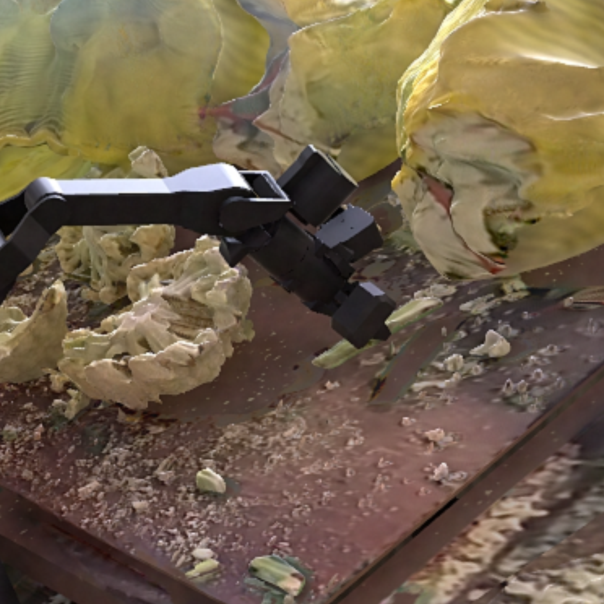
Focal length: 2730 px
<question>Give the depth of the leaf scrap @ [260, 565] relative to the camera. I need it in metres. Roughly is fine. Tell me briefly.</question>
<answer>The range from the camera to the leaf scrap @ [260, 565] is 2.7m.</answer>
<question>Give the depth of point [319, 291] relative to the camera. I need it in metres. Roughly is fine. Tell me briefly.</question>
<answer>The range from the camera to point [319, 291] is 2.8m.</answer>
<question>Give the depth of point [163, 33] relative to the camera. I need it in metres. Roughly is fine. Tell me briefly.</question>
<answer>The range from the camera to point [163, 33] is 3.2m.</answer>
<question>Give the depth of point [565, 195] relative to the camera. I need it in metres. Roughly is fine. Tell me briefly.</question>
<answer>The range from the camera to point [565, 195] is 2.8m.</answer>
<question>Give the depth of point [36, 98] relative to the camera. I need it in metres. Roughly is fine. Tell me briefly.</question>
<answer>The range from the camera to point [36, 98] is 3.2m.</answer>
<question>Give the depth of point [380, 333] relative to the camera. I need it in metres. Roughly is fine. Tell me briefly.</question>
<answer>The range from the camera to point [380, 333] is 2.9m.</answer>
<question>From this vantage point, how far off is point [453, 25], in metres? Roughly is fine. Tell me briefly.</question>
<answer>Point [453, 25] appears at a camera distance of 3.0m.</answer>
<question>Less than 2m between the lens and point [333, 194]?</question>
<answer>No.</answer>
